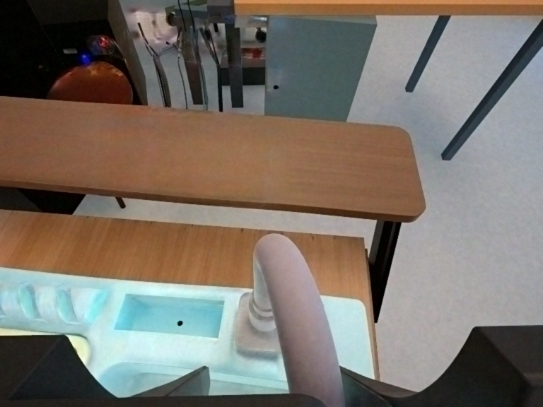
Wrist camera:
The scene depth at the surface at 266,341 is 26.0 centimetres.
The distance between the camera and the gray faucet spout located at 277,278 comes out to 11.3 centimetres.
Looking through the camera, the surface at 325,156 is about 37.0 centimetres away.
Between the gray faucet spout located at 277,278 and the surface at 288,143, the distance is 28.6 centimetres.
